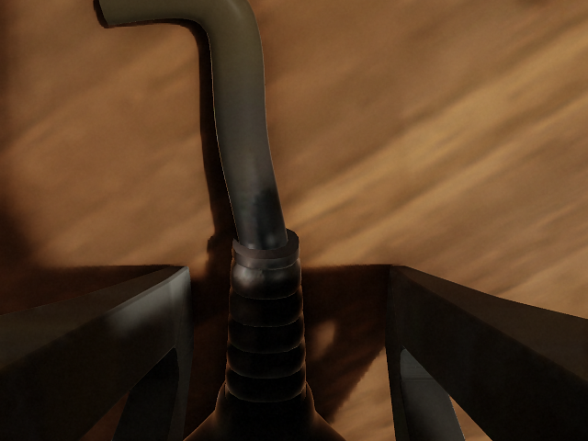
<question>Looking at this photo, what's the depth of point 76,6? I need it in mm. Return JSON.</question>
<answer>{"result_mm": 84}</answer>
<question>Find the distance between the black power plug near 259,352 and the camera. I need it in mm. Return JSON.</question>
<answer>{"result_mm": 101}</answer>
<question>Report the depth value at point 340,209. I need it in mm. Return JSON.</question>
<answer>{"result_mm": 102}</answer>
<question>depth check: point 142,341 vs point 372,338, which is farther
Return JSON.</question>
<answer>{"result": "point 372,338"}</answer>
